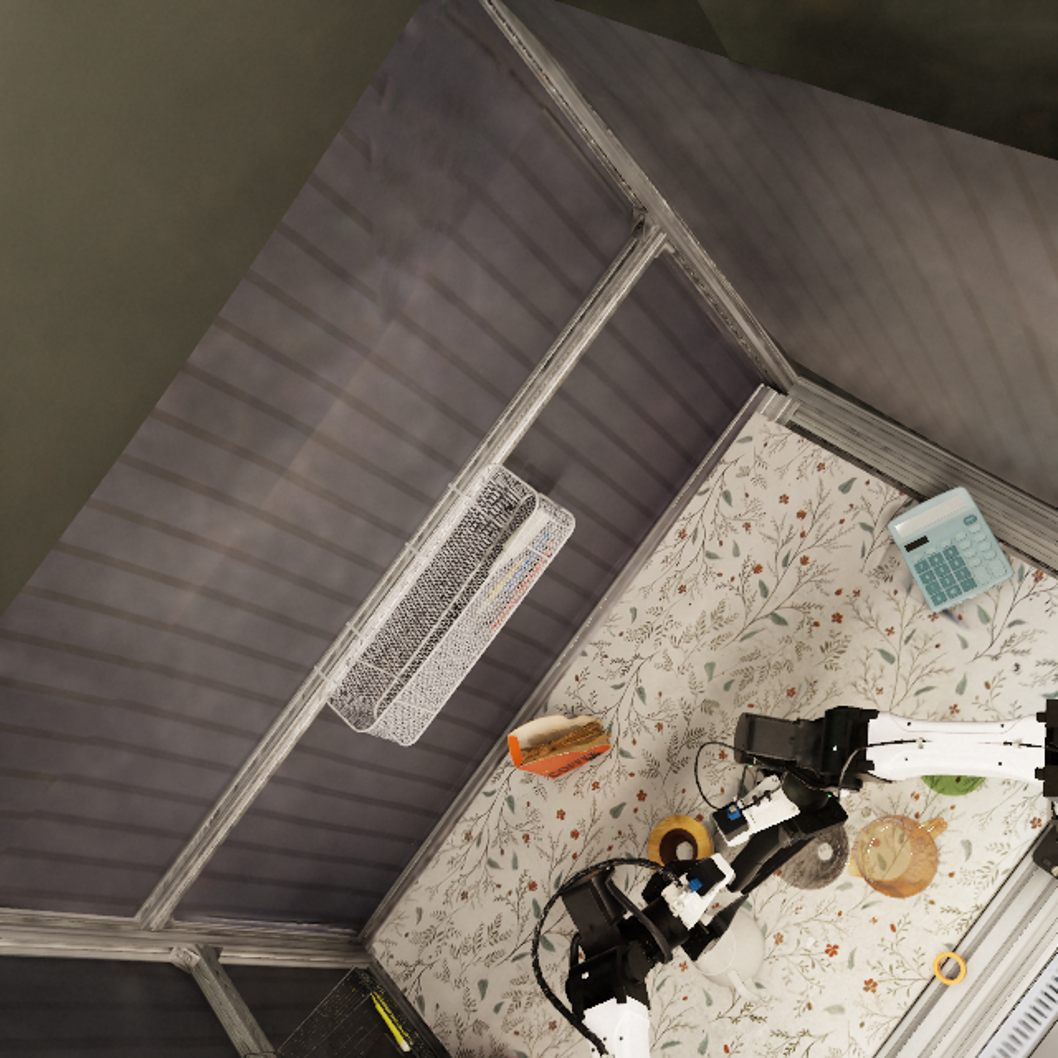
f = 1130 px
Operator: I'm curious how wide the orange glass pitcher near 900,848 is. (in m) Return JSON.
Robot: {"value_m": 0.1}
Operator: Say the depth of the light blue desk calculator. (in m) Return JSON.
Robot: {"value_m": 1.6}
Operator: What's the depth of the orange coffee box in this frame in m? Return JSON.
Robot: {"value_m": 1.8}
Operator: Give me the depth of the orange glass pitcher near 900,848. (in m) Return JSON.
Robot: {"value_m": 1.5}
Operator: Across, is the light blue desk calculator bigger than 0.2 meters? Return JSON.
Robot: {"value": false}
